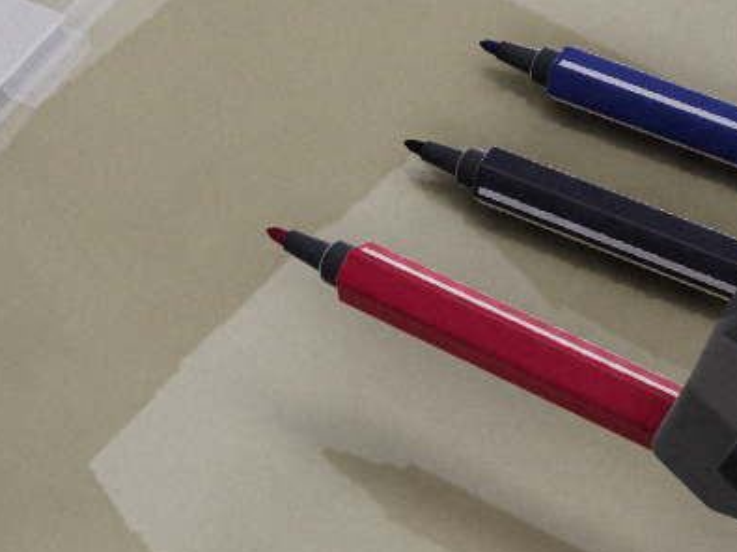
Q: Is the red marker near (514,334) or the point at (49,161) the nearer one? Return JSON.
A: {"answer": "red marker near (514,334)"}
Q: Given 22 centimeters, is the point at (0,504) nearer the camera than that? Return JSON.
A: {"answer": false}
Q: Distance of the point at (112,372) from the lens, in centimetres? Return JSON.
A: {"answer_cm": 37.4}
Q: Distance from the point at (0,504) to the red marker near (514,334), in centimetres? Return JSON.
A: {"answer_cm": 9.6}
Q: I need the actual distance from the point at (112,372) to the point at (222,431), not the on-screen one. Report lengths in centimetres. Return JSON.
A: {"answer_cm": 2.5}
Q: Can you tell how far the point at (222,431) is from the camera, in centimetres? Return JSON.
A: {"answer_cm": 36.3}
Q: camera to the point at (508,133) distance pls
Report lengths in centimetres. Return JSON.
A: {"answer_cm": 39.9}
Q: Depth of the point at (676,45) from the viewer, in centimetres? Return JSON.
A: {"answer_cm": 40.8}
